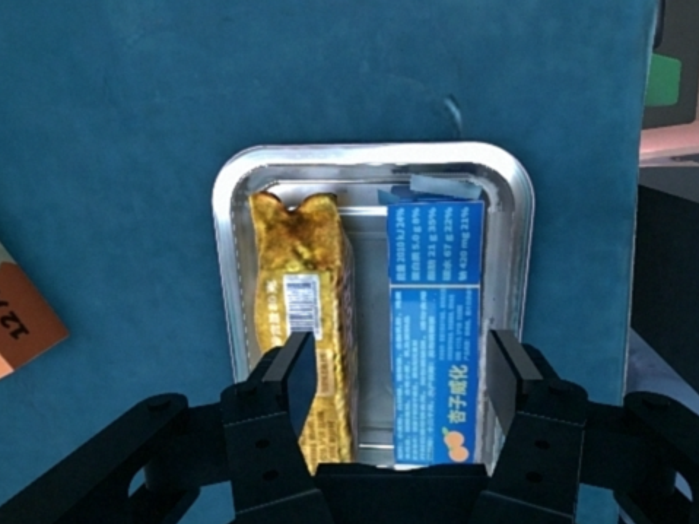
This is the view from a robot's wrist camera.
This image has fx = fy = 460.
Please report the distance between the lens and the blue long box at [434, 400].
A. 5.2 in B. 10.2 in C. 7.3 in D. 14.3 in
B
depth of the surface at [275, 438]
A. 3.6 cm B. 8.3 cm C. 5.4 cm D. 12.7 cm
B
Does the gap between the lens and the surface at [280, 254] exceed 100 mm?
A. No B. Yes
B
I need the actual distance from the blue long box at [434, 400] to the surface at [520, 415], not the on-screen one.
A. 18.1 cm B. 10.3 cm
A
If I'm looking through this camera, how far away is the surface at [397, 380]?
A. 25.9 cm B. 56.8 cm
A
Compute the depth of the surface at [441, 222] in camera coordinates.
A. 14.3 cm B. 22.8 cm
B
